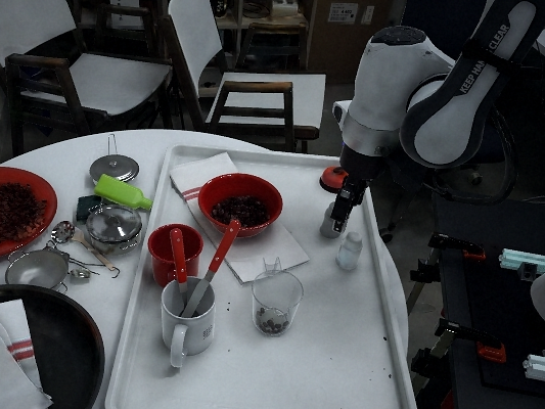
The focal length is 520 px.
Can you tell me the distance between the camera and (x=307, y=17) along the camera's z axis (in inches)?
97.26

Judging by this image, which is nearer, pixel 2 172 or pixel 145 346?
pixel 145 346

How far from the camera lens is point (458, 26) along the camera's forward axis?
6.831 ft

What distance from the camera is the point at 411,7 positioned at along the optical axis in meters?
1.979

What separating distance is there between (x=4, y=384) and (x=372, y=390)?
1.719ft

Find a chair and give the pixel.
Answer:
(235, 111)

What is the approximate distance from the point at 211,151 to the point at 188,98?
0.713 m

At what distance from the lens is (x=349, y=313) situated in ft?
2.977

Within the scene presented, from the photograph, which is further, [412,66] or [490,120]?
[490,120]

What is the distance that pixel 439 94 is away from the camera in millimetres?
626

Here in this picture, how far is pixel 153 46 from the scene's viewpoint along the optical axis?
6.907 feet

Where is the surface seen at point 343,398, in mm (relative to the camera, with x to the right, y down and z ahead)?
(107, 293, 787)

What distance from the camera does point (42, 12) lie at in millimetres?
2024

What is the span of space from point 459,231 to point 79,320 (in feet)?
2.304

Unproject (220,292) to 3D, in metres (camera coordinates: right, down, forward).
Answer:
(-0.091, 0.154, 0.909)

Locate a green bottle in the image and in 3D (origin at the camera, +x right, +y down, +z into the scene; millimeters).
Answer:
(107,189), at (-324, -29, 1024)

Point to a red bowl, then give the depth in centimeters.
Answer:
(263, 189), 105.8 centimeters

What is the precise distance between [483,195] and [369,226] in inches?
10.13

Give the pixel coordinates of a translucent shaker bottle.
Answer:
[352,241]

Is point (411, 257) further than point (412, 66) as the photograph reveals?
Yes

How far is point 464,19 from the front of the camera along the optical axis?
81.52 inches
